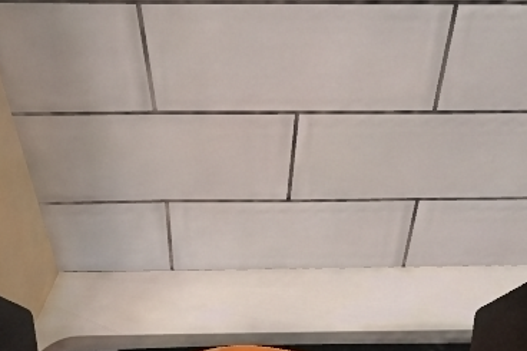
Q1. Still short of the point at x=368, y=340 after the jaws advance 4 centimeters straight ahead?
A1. yes

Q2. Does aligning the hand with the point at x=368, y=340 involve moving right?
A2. yes

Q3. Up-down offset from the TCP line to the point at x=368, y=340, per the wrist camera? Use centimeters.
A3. 5.3 centimeters down

